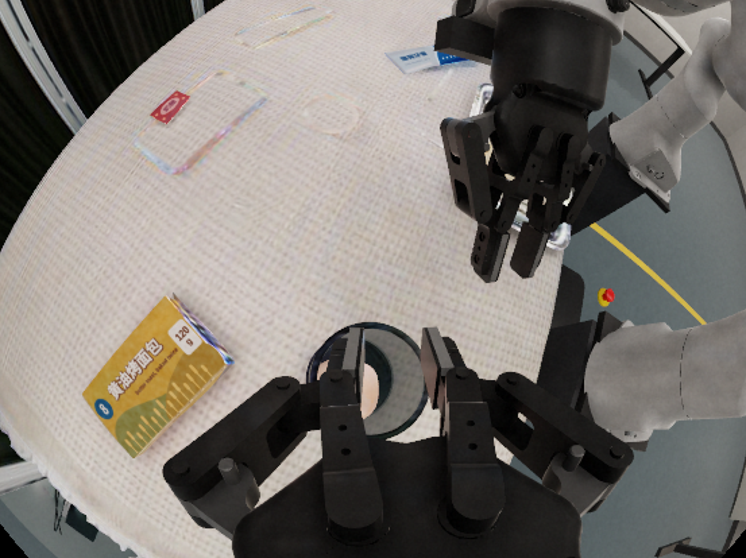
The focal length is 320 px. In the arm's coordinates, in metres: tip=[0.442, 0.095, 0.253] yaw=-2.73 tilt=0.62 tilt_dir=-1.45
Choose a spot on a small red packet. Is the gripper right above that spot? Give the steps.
Small red packet: pixel (178, 100)
Where the gripper would land: (350, 353)
Error right in the picture: about -0.248 m
Error up in the picture: about 0.301 m
Picture right, in the arm's axes = (cos(yaw), sin(yaw)) = (cos(-2.73), sin(-2.73)) = (-0.916, -0.400)
Picture up, in the arm's axes = (-sin(yaw), cos(yaw)) = (0.400, -0.916)
Move = error right * picture right + error up * picture up = -0.248 * (-0.916, -0.400) + 0.301 * (0.400, -0.916) = (0.348, -0.177) m
New position = tip + move = (0.442, 0.095) + (0.348, -0.177) = (0.790, -0.082) m
Length of the move = sqrt(0.348^2 + (-0.177)^2) = 0.390 m
Lined up (within 0.02 m)? 0.390 >= 0.02, so no
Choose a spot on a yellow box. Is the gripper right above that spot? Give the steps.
Yellow box: pixel (173, 347)
Where the gripper would land: (350, 353)
Error right in the picture: about -0.169 m
Error up in the picture: about -0.008 m
Picture right, in the arm's axes = (cos(yaw), sin(yaw)) = (cos(-2.73), sin(-2.73)) = (-0.916, -0.400)
Picture up, in the arm's axes = (-sin(yaw), cos(yaw)) = (0.400, -0.916)
Move = error right * picture right + error up * picture up = -0.169 * (-0.916, -0.400) + (-0.008) * (0.400, -0.916) = (0.152, 0.075) m
New position = tip + move = (0.442, 0.095) + (0.152, 0.075) = (0.594, 0.170) m
Length of the move = sqrt(0.152^2 + 0.075^2) = 0.169 m
Lined up (within 0.02 m)? 0.169 >= 0.02, so no
